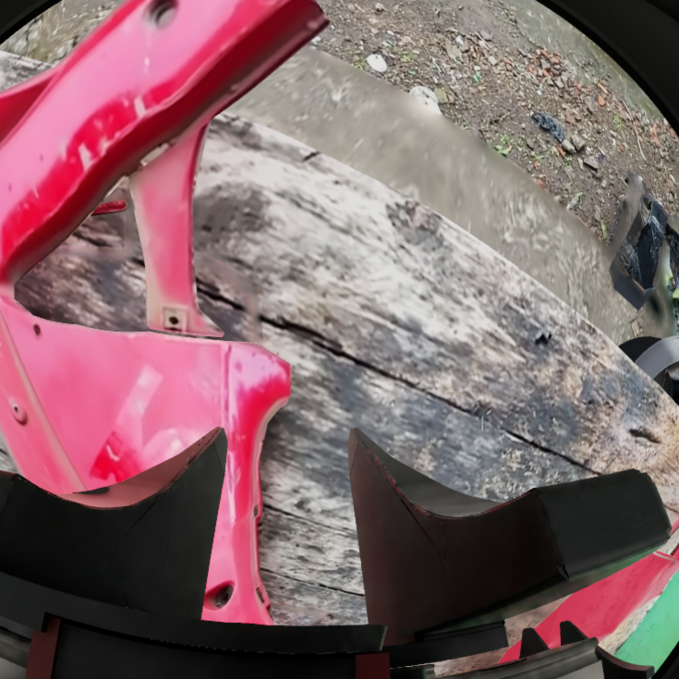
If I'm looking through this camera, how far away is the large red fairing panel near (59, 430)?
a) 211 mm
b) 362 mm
a
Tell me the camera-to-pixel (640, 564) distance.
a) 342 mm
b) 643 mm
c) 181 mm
a
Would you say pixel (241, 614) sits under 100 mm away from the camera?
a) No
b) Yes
a
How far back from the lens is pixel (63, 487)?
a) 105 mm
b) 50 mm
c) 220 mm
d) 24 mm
c
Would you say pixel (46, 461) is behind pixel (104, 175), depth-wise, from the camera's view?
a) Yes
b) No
a
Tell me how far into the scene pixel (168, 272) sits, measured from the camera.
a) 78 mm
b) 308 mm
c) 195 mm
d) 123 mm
c
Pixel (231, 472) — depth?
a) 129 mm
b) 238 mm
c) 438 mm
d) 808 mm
b
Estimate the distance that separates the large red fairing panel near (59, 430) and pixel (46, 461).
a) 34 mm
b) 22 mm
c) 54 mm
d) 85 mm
a
